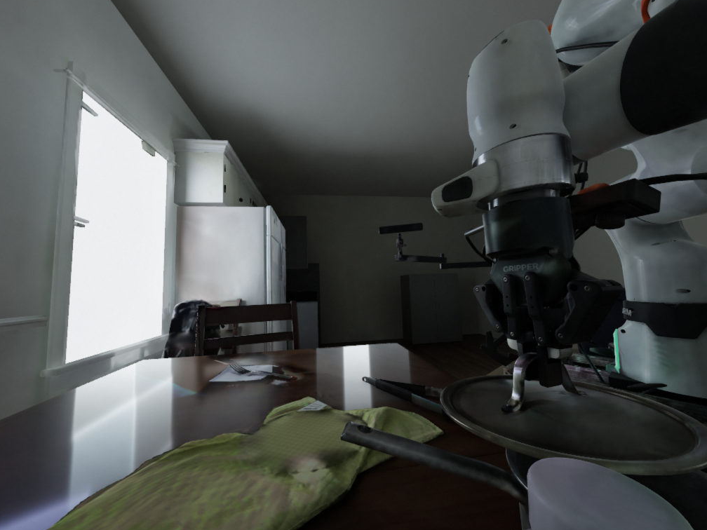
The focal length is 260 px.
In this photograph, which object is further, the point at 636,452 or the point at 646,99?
the point at 646,99

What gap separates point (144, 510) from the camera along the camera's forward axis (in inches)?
10.47

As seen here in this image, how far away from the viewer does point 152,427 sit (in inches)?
18.65

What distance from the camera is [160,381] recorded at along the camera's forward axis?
2.359ft

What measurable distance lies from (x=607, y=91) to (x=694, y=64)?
49 millimetres

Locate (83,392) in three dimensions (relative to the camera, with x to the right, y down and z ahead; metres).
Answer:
(-0.687, 0.326, 0.654)

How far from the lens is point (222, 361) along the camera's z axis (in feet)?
2.982

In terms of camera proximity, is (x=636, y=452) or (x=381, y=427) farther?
(x=381, y=427)

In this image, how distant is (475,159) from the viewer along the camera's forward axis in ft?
0.906

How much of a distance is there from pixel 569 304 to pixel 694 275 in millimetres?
320

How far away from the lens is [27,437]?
0.452m

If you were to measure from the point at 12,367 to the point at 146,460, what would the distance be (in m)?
1.216

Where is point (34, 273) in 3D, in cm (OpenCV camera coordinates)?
(-136.0, 3.3, 109.4)

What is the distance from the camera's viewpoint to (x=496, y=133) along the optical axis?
0.252 metres

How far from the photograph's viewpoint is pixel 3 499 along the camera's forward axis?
1.032ft

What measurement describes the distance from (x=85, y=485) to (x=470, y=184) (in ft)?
1.963
